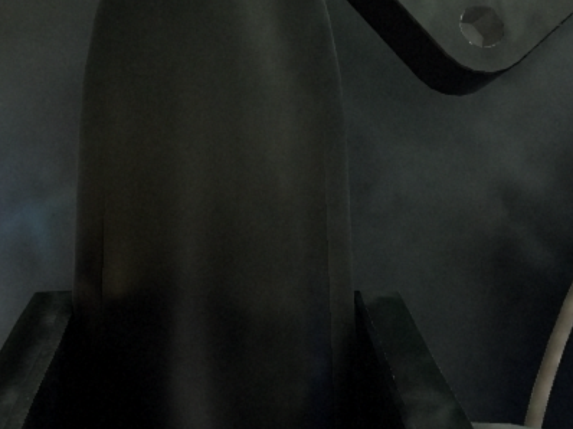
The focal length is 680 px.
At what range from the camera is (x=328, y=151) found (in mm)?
88

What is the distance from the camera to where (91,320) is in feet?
0.270

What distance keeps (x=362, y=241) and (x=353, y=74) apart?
0.044m

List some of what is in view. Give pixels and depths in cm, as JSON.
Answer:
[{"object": "black cylinder", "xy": [256, 213], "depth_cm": 8.0}]

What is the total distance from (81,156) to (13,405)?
0.034m

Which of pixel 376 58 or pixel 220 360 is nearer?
pixel 220 360

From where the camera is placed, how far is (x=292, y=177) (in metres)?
0.083

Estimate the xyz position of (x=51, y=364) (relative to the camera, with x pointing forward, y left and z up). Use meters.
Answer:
(0.076, 0.026, -0.017)

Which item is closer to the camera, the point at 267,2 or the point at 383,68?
the point at 267,2

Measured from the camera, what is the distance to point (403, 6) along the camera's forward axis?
0.547 ft

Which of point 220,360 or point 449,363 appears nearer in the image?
point 220,360

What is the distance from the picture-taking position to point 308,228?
83 millimetres

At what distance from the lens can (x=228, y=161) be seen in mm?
80

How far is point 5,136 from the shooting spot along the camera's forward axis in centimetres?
15.6

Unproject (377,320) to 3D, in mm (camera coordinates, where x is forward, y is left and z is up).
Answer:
(90, -11, -13)

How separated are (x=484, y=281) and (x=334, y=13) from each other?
7.8cm

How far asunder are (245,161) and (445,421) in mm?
35

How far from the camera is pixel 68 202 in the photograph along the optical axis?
15.7cm
